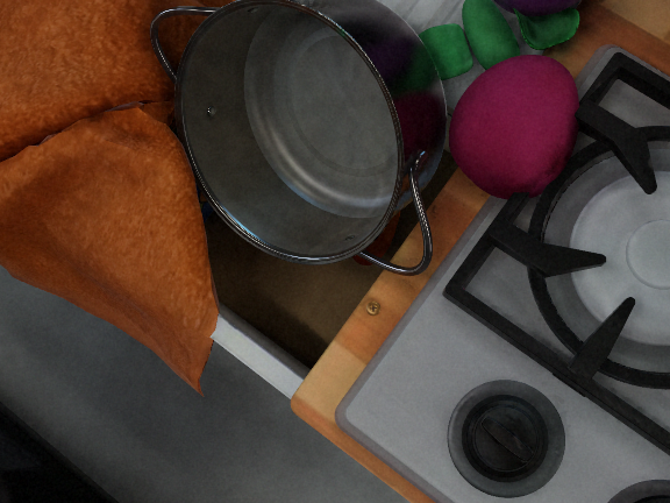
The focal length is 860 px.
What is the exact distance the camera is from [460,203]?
1.358 ft

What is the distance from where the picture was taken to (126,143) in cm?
42.2

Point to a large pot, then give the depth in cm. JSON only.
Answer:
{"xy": [272, 130], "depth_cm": 48.3}

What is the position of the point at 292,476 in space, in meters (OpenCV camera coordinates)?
(-0.047, 0.252, 0.966)

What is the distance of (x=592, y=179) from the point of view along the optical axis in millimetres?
391

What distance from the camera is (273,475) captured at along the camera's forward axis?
3.179 feet

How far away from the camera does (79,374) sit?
102.7 centimetres

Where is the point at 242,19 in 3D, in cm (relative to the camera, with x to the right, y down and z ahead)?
(-4.5, -11.3, 42.0)

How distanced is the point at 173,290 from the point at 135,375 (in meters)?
0.620

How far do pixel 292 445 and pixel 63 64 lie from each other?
63.6cm

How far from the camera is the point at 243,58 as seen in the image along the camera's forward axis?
0.457 meters

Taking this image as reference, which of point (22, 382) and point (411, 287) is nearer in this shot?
point (411, 287)

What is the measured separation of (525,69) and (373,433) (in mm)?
176

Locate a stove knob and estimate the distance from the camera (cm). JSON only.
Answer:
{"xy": [494, 424], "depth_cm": 35.8}

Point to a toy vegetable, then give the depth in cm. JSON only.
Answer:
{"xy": [505, 133], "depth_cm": 37.6}

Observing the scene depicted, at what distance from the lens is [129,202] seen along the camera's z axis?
431 millimetres

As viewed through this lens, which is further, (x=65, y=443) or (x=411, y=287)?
(x=65, y=443)

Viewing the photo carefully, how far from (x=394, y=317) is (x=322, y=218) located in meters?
0.083

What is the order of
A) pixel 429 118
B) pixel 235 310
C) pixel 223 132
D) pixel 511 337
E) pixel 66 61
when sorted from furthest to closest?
1. pixel 235 310
2. pixel 223 132
3. pixel 66 61
4. pixel 429 118
5. pixel 511 337

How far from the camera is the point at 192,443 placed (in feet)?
3.249
